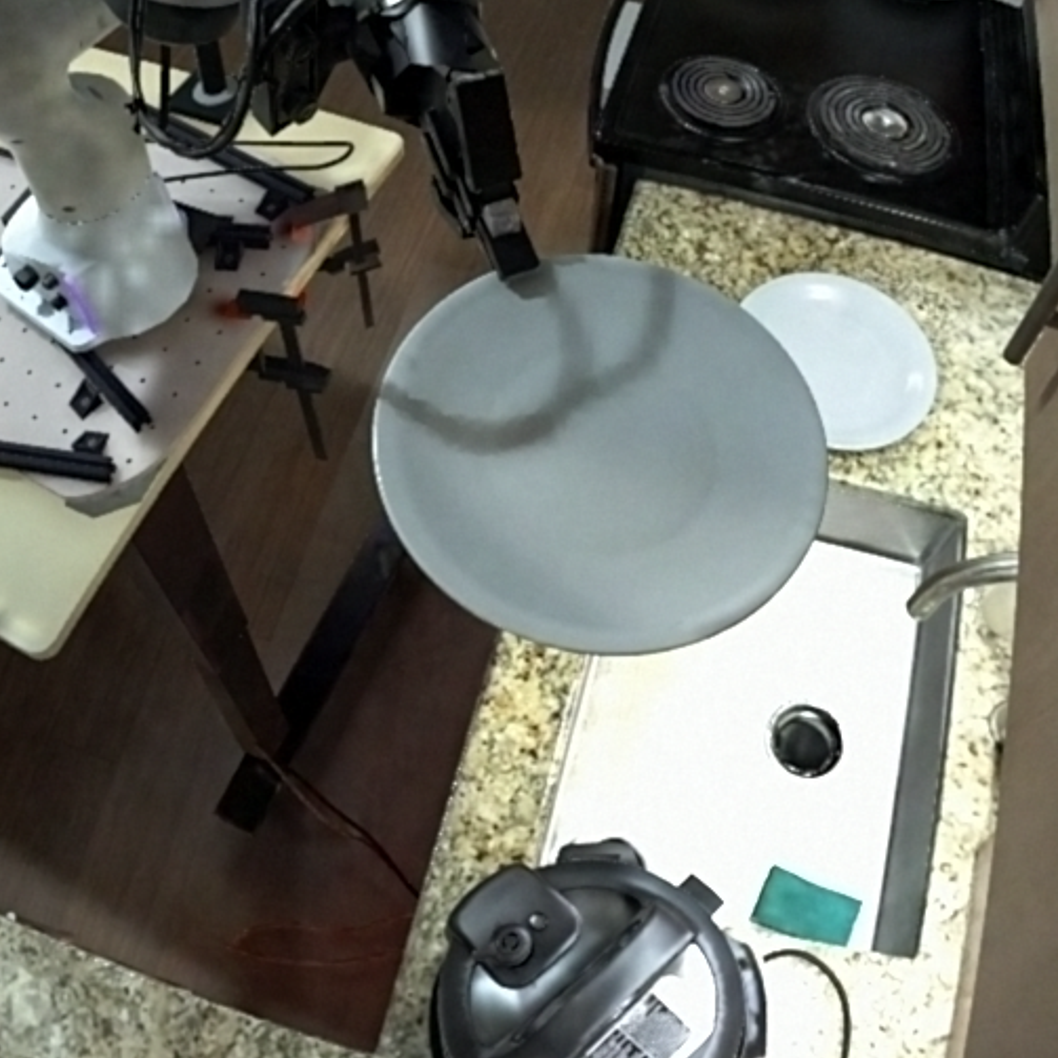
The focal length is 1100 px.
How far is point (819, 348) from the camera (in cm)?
132.8
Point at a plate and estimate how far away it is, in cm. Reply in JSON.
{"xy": [573, 457], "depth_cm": 53.8}
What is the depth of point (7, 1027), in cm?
86.6
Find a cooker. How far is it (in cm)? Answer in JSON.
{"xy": [638, 964], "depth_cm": 69.9}
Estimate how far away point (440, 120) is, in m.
0.560
